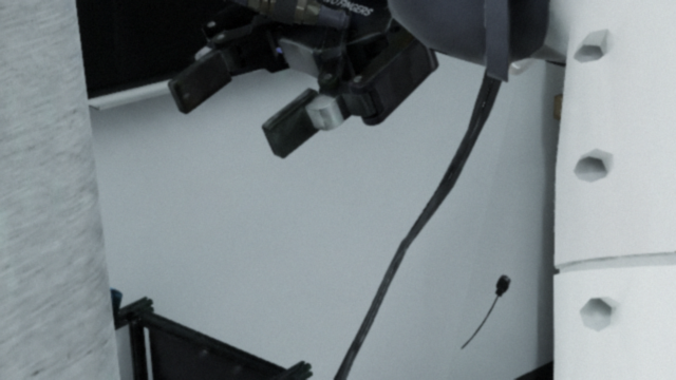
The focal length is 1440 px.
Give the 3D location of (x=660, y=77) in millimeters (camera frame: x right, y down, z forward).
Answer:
(71, -25, 316)

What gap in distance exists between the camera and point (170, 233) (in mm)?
2269

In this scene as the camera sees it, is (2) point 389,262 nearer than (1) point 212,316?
No

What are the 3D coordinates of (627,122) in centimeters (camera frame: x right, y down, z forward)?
(6.5, -1.5, 32.1)

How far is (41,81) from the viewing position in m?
0.727

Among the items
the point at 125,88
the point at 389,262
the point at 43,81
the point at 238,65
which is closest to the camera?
the point at 43,81

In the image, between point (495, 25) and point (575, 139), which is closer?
point (575, 139)

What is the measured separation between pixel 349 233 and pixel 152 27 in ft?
2.021

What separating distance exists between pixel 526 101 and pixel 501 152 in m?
0.108

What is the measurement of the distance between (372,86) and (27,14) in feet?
0.590

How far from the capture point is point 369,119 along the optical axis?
30.10 inches

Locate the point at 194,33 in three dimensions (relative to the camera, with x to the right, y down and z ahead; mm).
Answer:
(-214, -234, 2143)

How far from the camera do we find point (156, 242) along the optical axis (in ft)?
7.401

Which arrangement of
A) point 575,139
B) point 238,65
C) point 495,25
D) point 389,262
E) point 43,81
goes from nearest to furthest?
point 575,139
point 495,25
point 43,81
point 238,65
point 389,262

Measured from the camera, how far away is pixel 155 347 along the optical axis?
2229mm

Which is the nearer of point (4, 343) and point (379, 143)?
point (4, 343)

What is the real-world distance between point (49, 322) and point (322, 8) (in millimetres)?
223

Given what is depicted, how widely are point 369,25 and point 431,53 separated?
4.2 centimetres

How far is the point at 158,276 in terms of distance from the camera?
7.475 feet

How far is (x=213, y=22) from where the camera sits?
2.801 feet

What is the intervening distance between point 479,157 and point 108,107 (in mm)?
892

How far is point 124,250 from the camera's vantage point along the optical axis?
2.218 meters

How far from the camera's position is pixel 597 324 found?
1.094 feet
